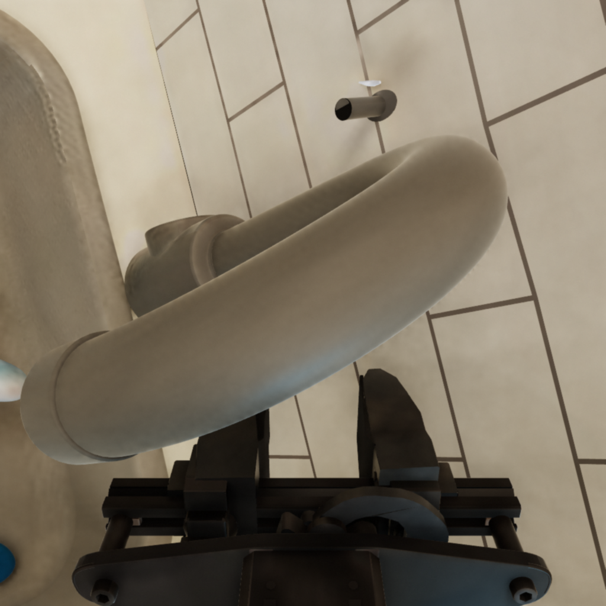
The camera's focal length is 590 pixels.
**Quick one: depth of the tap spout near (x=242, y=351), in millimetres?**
I'd estimate 88 mm.

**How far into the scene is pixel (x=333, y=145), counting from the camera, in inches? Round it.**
About 8 in from the camera.

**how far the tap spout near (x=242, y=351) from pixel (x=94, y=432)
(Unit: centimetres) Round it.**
Best guess: 3 cm.

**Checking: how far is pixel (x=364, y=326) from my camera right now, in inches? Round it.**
Its depth is about 4 in.

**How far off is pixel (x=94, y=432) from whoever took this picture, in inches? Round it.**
Close to 4 in.

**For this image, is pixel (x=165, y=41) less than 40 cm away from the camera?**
yes

